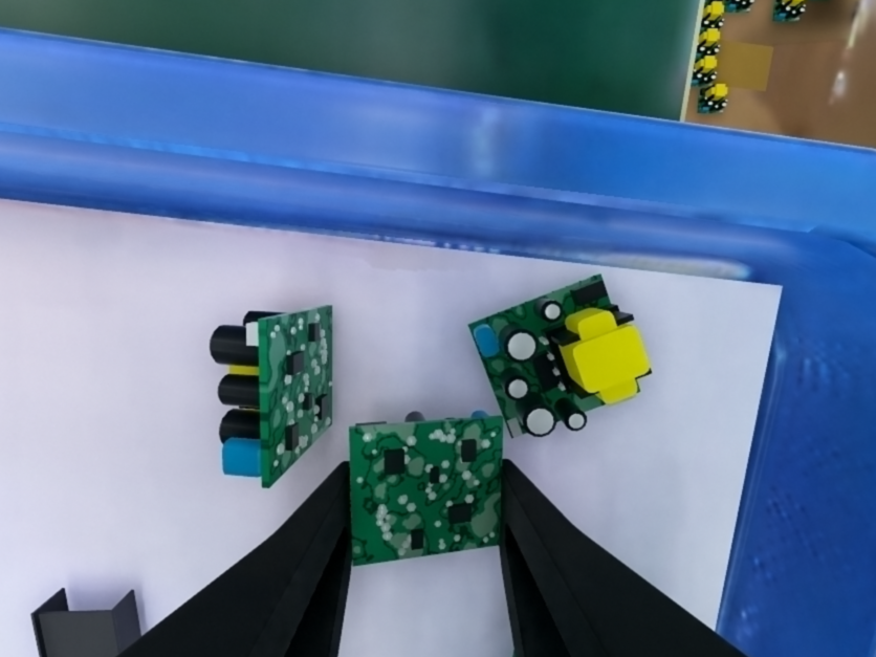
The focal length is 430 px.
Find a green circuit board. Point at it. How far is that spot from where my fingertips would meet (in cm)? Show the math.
Where the fingertips would meet: pixel (426, 480), depth ≈ 10.9 cm
Green circuit board: pixel (426, 503), depth ≈ 9.8 cm
Ahead = object depth - fingertip depth = 9.8 - 10.9 = -1.1 cm
Right of the fingertips ≈ 0.1 cm
Down from the fingertips ≈ 0.2 cm
Total distance = sqrt(ahead^2 + right^2 + down^2) = sqrt((-1.1)^2 + 0.1^2 + 0.2^2) = 1.1 cm
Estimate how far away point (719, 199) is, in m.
0.083
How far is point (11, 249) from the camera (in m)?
0.108
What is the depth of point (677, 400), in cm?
11.3
